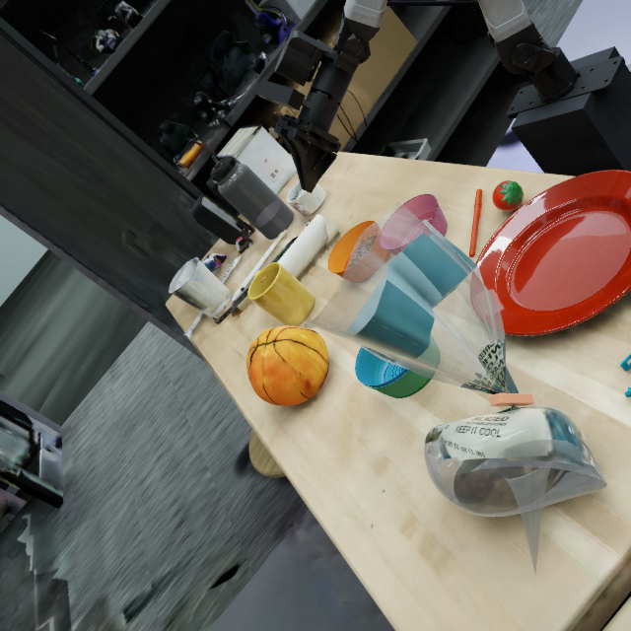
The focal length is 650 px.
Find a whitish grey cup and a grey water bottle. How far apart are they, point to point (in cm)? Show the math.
Whitish grey cup: pixel (211, 296), depth ≈ 151.1 cm
Grey water bottle: pixel (273, 221), depth ≈ 154.2 cm
Offset across the image ≈ 22.8 cm
Depth offset = 154.2 - 151.1 = 3.1 cm
Distance = sqrt(offset across the image^2 + depth offset^2) = sqrt(22.8^2 + 3.1^2) = 23.0 cm
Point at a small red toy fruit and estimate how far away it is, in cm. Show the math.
Location: (503, 197)
Edges: (497, 185), (518, 206)
Size in pixels = sqrt((518 - 497)^2 + (206 - 185)^2) = 30 px
Physical size ≈ 4.4 cm
Depth = focal length * physical size / size in pixels = 650 * 4.4 / 30 = 95.3 cm
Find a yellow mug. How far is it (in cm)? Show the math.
Location: (286, 303)
Edges: (255, 274), (308, 316)
Size in pixels = sqrt((308 - 255)^2 + (316 - 274)^2) = 68 px
Physical size ≈ 13.3 cm
Depth = focal length * physical size / size in pixels = 650 * 13.3 / 68 = 127.1 cm
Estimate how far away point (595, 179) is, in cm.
85.0
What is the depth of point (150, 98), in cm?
241.9
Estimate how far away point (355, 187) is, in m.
1.430
